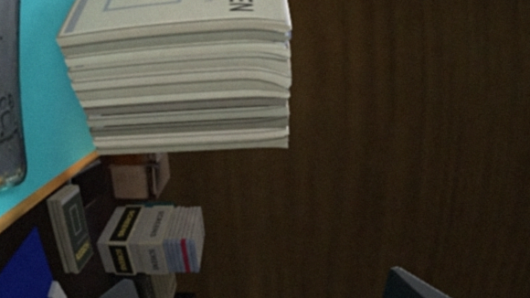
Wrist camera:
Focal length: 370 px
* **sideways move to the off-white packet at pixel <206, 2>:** Left: 31 millimeters
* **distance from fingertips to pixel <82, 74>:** 213 millimeters
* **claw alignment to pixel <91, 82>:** Left: 118 millimeters, up: 25 millimeters
